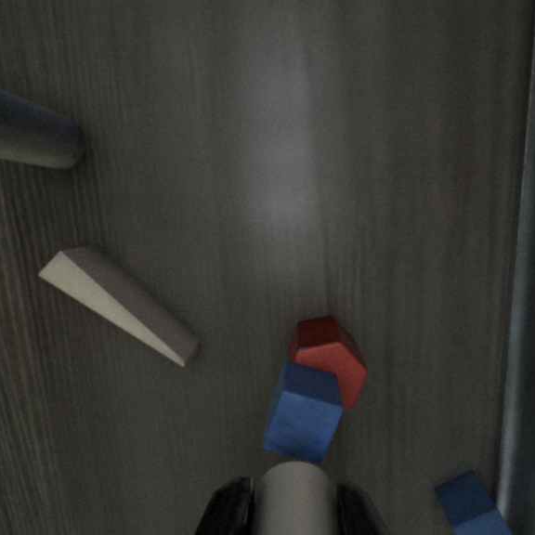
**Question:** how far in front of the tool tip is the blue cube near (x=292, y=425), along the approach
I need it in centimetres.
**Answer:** about 2.6 centimetres

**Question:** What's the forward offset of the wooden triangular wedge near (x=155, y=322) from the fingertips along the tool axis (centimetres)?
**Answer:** about 7.6 centimetres

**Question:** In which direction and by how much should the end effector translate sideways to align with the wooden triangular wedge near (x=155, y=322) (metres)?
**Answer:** 0.080 metres left

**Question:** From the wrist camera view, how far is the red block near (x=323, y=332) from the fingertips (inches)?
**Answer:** about 3.2 inches

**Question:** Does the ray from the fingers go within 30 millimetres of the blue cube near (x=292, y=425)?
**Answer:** yes

